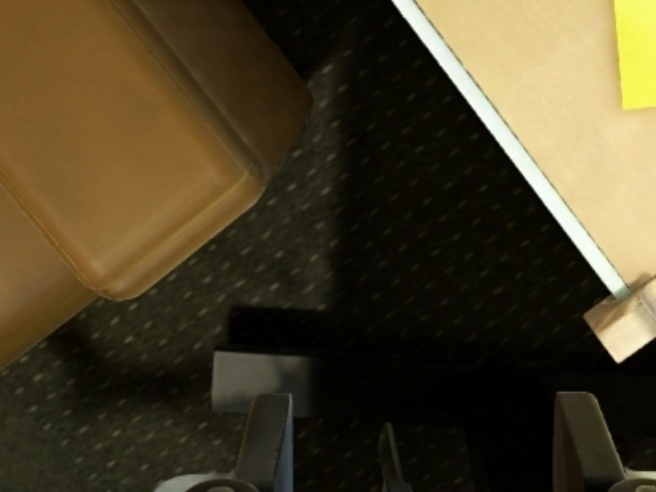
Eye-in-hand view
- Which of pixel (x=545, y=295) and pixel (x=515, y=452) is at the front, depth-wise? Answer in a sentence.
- When pixel (x=545, y=295) and pixel (x=515, y=452) are compared by distance to the camera, the closer is pixel (x=515, y=452).
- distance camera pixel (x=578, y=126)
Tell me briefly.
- Pixel (x=578, y=126) is at a depth of 57 cm.
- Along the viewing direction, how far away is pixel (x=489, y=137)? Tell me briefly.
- The camera is separated from pixel (x=489, y=137) by 127 cm.
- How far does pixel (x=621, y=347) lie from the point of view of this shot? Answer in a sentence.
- From the viewpoint of this photo, pixel (x=621, y=347) is 57 cm away.
